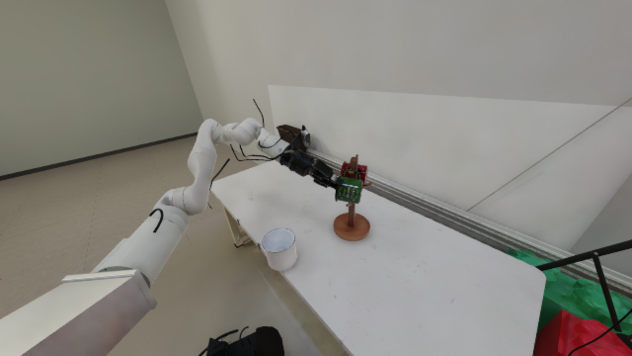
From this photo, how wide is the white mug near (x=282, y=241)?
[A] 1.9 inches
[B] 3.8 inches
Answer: B
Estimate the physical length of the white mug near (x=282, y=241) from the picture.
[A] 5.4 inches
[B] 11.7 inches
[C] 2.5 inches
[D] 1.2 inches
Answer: A
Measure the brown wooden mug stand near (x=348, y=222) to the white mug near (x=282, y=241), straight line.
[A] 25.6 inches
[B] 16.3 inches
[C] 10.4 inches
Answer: C
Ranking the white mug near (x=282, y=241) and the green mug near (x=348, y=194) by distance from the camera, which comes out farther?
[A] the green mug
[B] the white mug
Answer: B
